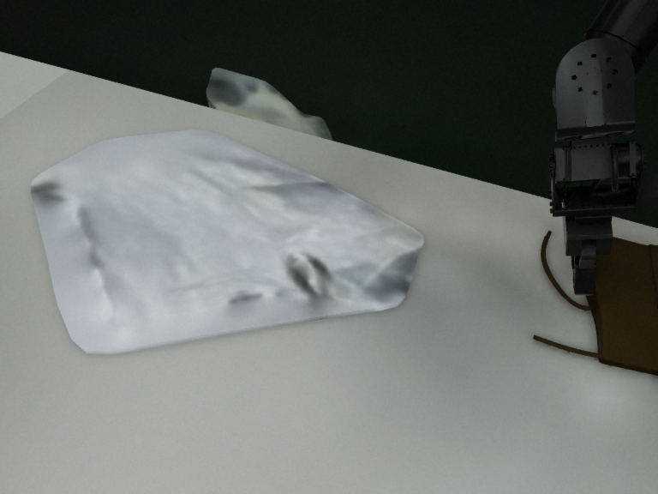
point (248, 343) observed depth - 844 mm
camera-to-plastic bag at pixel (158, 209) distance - 1018 mm
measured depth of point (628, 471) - 690 mm
